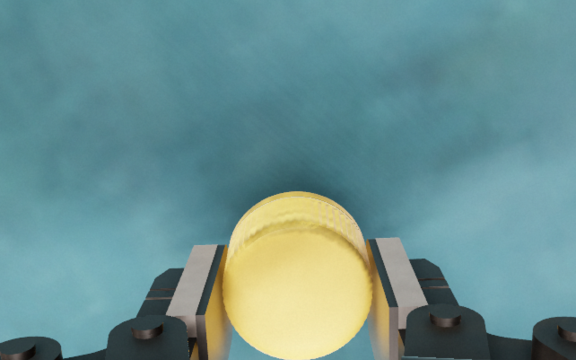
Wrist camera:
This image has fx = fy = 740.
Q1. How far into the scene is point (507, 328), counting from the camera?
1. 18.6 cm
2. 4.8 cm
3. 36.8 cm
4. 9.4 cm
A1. 1

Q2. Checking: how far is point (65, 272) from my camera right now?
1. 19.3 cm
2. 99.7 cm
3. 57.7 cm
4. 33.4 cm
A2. 1

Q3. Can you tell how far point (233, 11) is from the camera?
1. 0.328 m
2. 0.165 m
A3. 2

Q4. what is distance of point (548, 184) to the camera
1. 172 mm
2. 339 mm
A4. 1

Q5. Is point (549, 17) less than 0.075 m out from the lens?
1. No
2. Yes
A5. 1

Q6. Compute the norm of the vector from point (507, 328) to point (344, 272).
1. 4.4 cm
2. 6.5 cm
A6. 2

